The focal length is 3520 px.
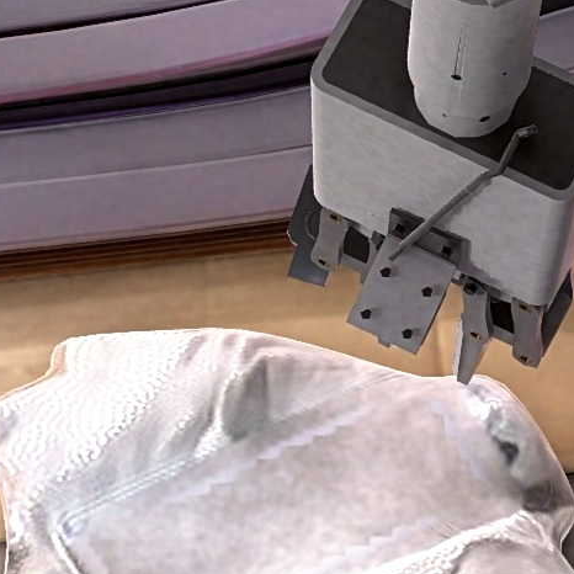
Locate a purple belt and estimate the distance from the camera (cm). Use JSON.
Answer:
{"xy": [142, 52], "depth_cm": 157.6}

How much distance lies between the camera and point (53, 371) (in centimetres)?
151.0

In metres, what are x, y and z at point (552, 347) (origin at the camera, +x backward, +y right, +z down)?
(-1.535, 0.116, 0.027)

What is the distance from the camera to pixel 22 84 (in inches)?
62.00

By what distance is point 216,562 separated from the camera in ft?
4.747

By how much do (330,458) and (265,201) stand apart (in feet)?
0.449

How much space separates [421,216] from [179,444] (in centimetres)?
30.0

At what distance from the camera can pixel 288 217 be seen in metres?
1.547

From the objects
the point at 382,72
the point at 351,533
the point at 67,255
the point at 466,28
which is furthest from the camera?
the point at 67,255

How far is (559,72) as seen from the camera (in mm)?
1155

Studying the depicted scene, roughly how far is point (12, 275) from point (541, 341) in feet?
1.217

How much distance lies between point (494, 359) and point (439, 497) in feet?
0.321

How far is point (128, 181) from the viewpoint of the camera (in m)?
1.558

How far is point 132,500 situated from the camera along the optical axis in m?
1.464

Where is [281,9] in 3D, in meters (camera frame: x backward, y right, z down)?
(-1.573, -0.002, -0.124)

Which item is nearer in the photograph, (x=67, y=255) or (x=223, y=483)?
(x=223, y=483)

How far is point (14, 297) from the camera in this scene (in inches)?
61.65

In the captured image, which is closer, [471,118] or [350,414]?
[471,118]
